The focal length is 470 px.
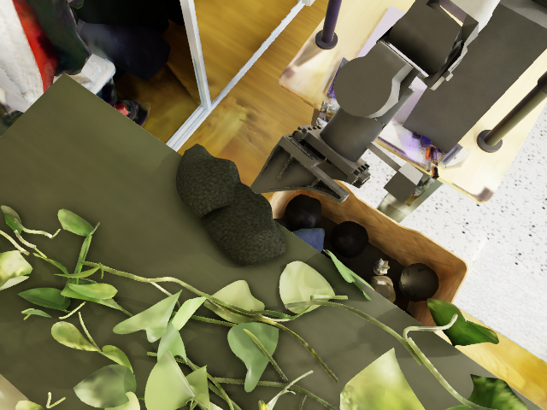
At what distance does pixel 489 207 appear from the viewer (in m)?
2.262

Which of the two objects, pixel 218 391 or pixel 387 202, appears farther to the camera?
pixel 387 202

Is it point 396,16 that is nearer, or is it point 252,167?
point 396,16

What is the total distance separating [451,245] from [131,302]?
186.2cm

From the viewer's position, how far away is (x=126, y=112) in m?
2.048

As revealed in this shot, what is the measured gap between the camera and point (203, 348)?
62.5 centimetres

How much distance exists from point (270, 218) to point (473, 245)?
1.798 m

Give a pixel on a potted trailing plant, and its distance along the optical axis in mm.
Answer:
[305,290], 651 mm

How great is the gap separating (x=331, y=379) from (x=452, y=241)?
69.06 inches

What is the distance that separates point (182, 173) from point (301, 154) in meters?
0.219

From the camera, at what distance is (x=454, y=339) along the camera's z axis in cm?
66.5

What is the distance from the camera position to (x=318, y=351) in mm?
630

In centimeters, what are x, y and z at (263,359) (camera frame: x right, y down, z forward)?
(-1.3, 19.8, 59.7)

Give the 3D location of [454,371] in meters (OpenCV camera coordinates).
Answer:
(0.240, 0.222, 0.629)

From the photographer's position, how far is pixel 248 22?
215.9cm

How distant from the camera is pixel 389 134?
50.62 inches

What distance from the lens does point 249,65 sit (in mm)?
2464

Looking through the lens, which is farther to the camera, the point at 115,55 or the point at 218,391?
the point at 115,55
